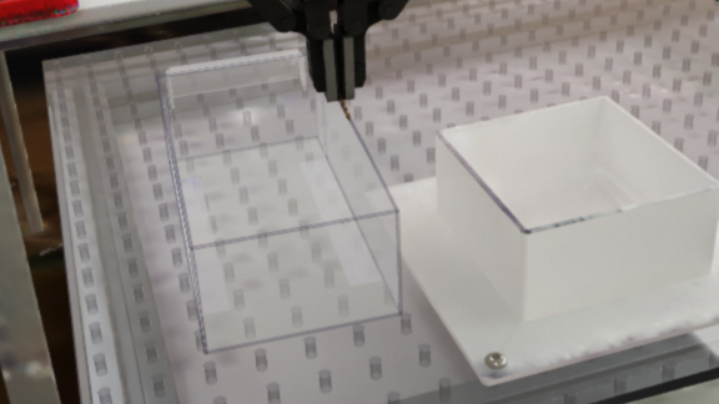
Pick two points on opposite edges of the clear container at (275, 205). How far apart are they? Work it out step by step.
Actual size ≈ 10.5 cm
Edges: (178, 212), (381, 175)
Size in the image = √((381 − 178)² + (212 − 175)²) = 206 px
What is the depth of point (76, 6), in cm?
107.3
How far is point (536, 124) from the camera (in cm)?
57.0
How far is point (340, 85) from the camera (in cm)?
53.6
